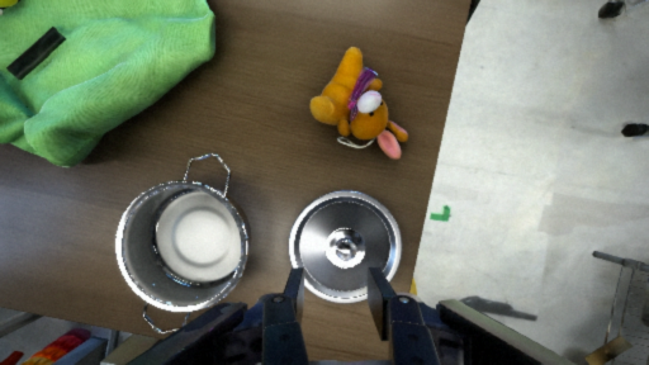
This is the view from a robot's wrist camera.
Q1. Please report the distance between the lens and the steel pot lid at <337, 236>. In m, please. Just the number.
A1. 0.201

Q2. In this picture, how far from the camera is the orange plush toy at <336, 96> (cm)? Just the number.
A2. 17.3

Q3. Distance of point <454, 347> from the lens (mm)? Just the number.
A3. 88

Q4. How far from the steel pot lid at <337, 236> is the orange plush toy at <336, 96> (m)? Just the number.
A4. 0.113

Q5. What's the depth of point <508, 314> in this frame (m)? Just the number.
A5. 0.919

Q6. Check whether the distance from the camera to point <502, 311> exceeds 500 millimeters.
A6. Yes.

